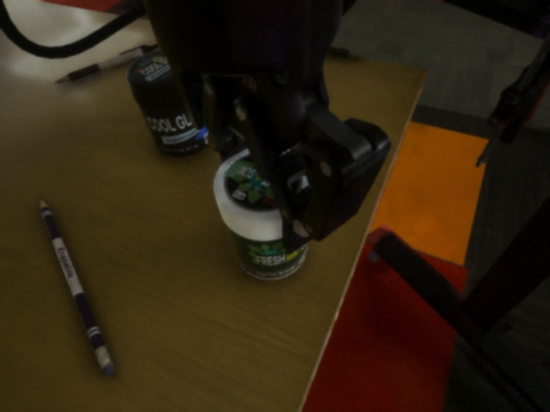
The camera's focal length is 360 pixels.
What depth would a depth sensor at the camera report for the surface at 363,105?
391 mm
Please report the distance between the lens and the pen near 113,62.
470 mm
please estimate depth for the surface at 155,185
335 mm
